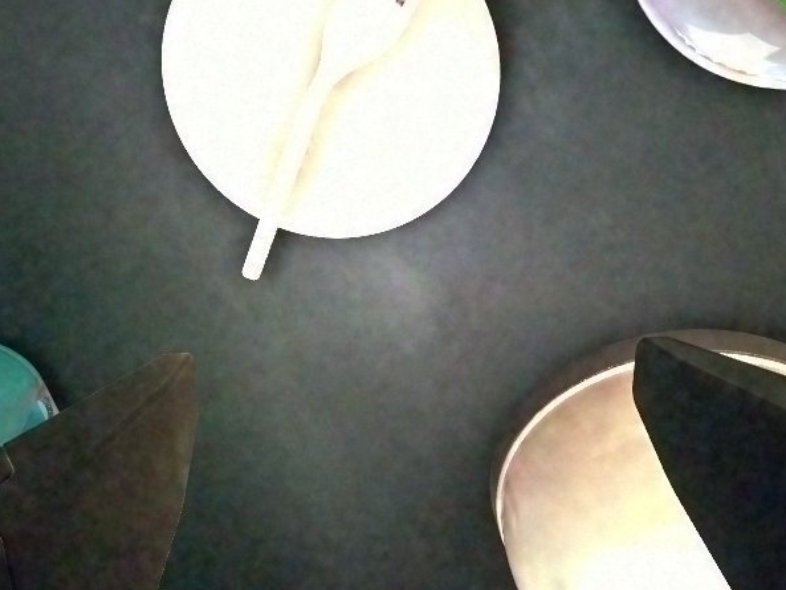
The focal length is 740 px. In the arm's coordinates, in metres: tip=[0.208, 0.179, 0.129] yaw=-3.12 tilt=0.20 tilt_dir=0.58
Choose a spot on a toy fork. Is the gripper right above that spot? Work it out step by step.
Toy fork: pixel (354, 32)
Going straight down, the gripper lands at: (440, 150)
Gap right in the picture ≈ -0.024 m
Gap up in the picture ≈ 0.035 m
Picture right, in the arm's axes = (cos(yaw), sin(yaw)) = (cos(-3.12), sin(-3.12)) = (-1.000, -0.022)
Picture up, in the arm's axes = (-sin(yaw), cos(yaw)) = (0.022, -1.000)
Move = gap right · picture right + gap up · picture up = -0.024 · (-1.000, -0.022) + 0.035 · (0.022, -1.000) = (0.025, -0.034) m
Target = tip + move = (0.208, 0.179) + (0.025, -0.034) = (0.233, 0.145) m
Length of the move = √(0.025² + (-0.034)²) = 0.042 m
Lined up (within 0.02 m)? 0.042 ≥ 0.02, so no
